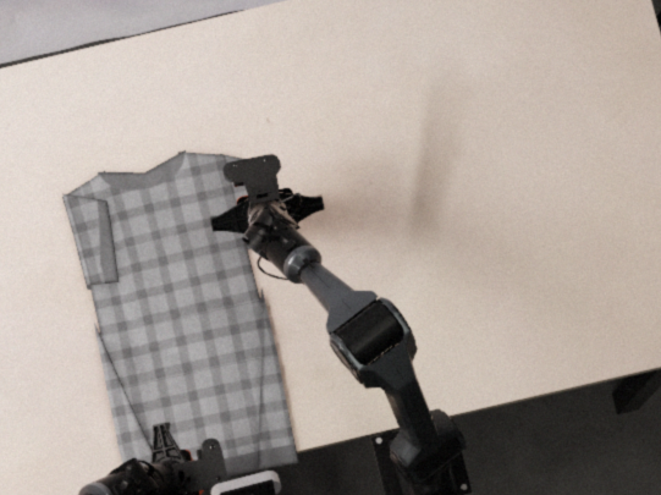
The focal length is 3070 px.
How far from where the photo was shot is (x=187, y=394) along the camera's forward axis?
4471mm

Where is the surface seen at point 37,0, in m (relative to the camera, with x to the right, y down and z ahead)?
(-0.450, -0.379, 4.705)

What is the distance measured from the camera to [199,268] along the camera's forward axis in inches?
177.59

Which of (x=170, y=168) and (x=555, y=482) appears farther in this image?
(x=555, y=482)

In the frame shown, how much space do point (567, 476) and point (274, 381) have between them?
92.4 centimetres

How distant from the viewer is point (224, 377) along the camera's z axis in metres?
4.479

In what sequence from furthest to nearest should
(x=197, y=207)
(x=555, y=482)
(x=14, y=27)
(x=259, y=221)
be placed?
(x=555, y=482), (x=14, y=27), (x=197, y=207), (x=259, y=221)

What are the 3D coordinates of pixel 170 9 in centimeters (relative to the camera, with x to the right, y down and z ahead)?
(-25.7, -38.3, 493.0)

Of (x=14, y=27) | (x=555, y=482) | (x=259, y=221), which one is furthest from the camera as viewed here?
(x=555, y=482)

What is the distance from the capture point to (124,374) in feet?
14.673

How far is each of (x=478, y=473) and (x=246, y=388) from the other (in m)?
0.861

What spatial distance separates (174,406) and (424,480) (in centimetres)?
39.1

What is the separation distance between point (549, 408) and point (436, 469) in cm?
97.3

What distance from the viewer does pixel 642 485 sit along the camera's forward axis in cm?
524.1

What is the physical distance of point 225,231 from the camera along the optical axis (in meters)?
4.524

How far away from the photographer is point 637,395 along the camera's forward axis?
199.50 inches

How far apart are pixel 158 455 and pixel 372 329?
434 millimetres

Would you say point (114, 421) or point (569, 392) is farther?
point (569, 392)

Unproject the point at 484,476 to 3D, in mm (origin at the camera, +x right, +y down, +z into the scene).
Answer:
(262, 389, 5231)

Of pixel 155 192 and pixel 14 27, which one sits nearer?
pixel 155 192

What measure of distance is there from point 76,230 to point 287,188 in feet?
1.074

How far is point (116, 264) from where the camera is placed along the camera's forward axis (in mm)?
4506

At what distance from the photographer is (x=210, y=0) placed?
4944 millimetres
